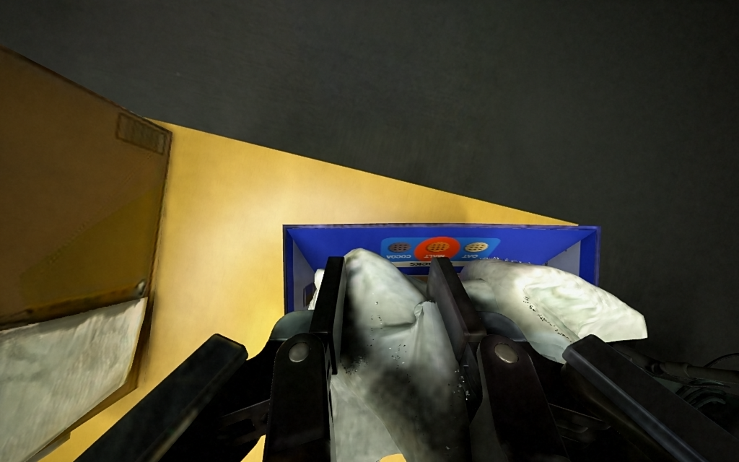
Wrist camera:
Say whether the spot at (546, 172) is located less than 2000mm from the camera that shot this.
yes
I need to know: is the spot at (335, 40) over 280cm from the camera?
no
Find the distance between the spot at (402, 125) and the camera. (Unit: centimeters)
roughly 114.5cm
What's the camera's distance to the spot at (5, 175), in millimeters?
roughly 233mm
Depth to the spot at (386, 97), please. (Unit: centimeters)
roughly 114.5cm
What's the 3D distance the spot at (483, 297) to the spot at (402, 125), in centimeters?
roughly 118.6cm
